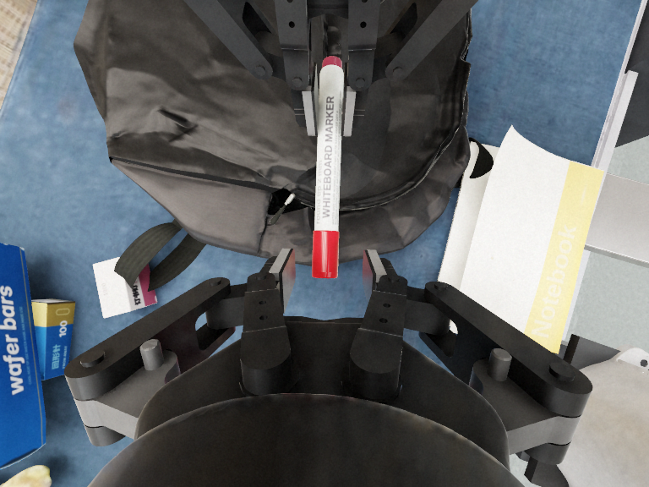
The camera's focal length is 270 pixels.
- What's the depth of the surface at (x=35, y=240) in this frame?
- 0.340 meters
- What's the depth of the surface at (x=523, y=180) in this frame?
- 0.290 meters
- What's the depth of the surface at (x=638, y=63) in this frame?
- 0.342 meters
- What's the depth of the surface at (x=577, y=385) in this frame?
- 0.066 meters
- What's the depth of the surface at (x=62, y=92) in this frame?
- 0.344 meters
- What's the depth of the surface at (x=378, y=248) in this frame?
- 0.282 meters
